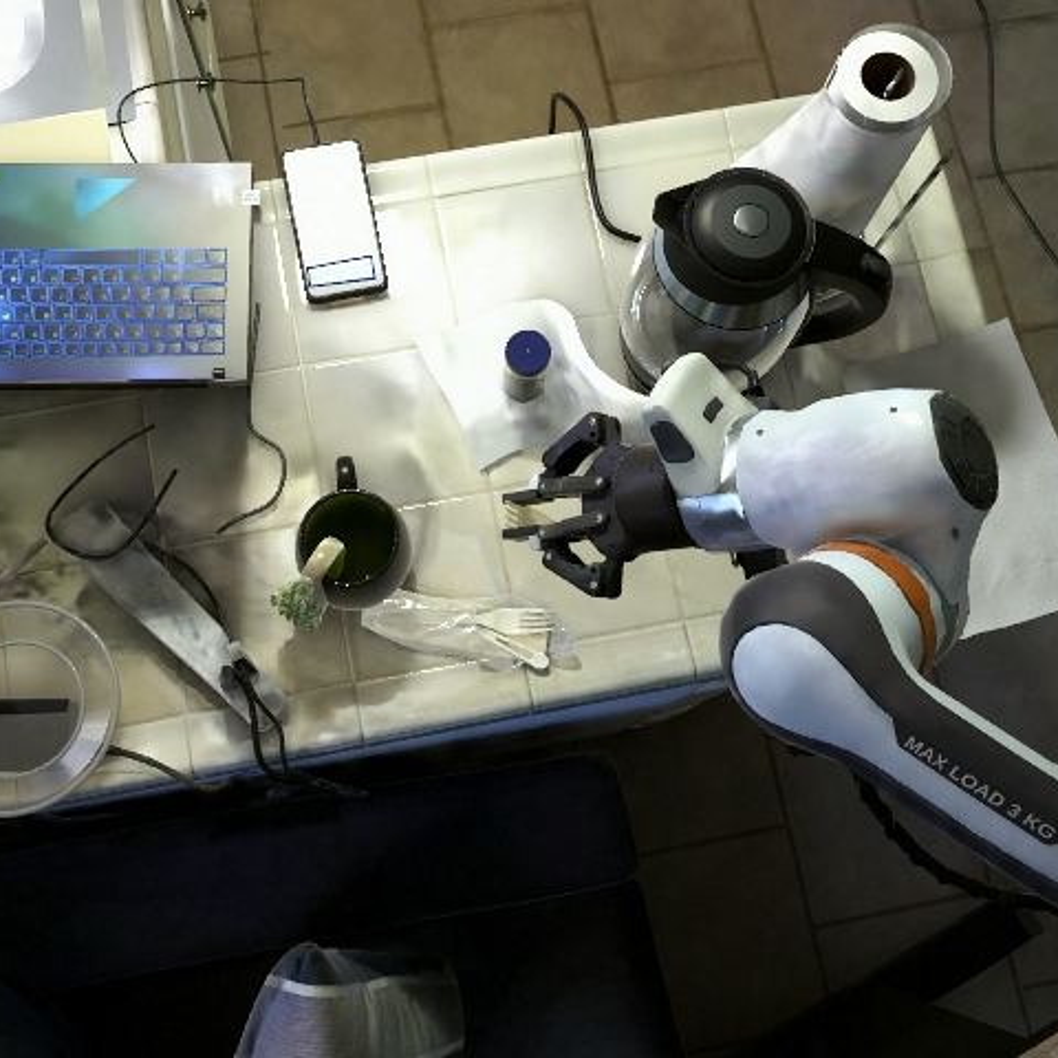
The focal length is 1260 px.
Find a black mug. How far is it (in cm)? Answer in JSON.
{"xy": [371, 527], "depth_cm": 116.4}
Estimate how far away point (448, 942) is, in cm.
157.8
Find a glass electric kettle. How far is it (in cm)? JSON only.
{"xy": [770, 263], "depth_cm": 98.2}
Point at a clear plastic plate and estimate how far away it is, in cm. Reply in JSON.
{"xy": [25, 746], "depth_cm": 109.0}
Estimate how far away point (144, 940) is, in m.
1.39
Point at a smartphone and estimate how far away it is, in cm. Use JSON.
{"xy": [338, 212], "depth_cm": 122.8}
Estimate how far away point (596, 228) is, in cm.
125.0
